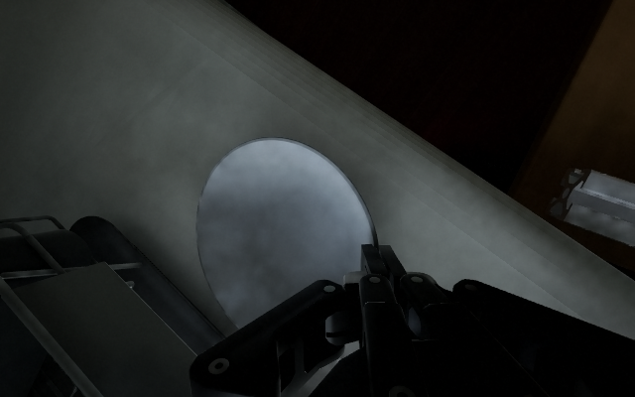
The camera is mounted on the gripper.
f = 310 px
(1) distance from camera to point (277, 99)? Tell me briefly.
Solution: Along the camera's viewing axis, point (277, 99) is 243 mm out.
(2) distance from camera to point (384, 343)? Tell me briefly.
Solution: Along the camera's viewing axis, point (384, 343) is 79 mm out.
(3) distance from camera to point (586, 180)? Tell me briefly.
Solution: Along the camera's viewing axis, point (586, 180) is 216 mm out.
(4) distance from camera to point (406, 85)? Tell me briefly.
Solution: Along the camera's viewing axis, point (406, 85) is 1056 mm out.
